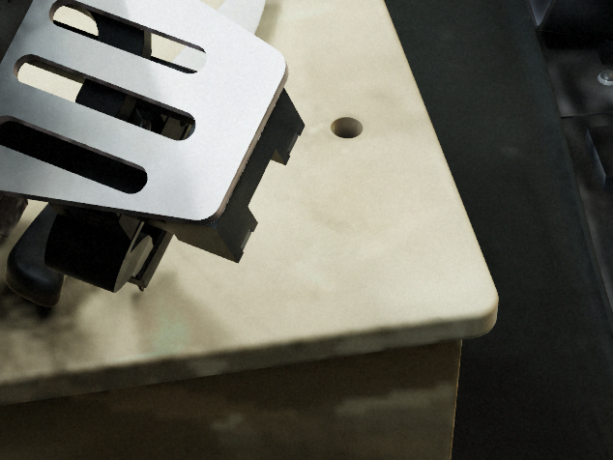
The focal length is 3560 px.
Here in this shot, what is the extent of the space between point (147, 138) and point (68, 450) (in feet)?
0.487

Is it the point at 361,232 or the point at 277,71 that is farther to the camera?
the point at 361,232

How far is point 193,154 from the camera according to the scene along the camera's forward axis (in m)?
0.763

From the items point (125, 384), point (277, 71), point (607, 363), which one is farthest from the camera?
point (607, 363)

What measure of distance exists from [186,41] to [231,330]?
0.122 m

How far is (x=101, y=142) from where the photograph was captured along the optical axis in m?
0.768

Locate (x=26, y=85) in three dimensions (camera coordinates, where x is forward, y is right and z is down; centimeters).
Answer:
(77.7, -6.1, -3.2)

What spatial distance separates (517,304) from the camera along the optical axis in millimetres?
1044

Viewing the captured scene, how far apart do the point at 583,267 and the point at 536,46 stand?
0.100 metres

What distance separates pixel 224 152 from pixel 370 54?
0.197 m

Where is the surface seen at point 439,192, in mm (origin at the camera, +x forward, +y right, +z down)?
(914, 34, -10)

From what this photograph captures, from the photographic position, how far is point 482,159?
109.0 centimetres

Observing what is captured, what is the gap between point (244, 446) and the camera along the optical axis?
90.6cm

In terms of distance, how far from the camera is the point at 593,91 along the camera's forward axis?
43.91 inches

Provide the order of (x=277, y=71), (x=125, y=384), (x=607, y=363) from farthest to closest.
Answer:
1. (x=607, y=363)
2. (x=125, y=384)
3. (x=277, y=71)

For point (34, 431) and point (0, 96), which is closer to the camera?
point (0, 96)

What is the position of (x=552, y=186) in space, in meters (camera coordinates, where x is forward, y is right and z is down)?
(1.082, 0.075, -0.013)

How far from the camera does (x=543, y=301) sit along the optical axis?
1.045 meters

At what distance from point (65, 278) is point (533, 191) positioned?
23.4 cm

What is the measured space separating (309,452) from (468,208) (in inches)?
7.04

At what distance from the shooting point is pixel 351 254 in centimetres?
89.6

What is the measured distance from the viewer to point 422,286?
2.915ft

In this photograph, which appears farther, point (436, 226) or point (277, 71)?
point (436, 226)
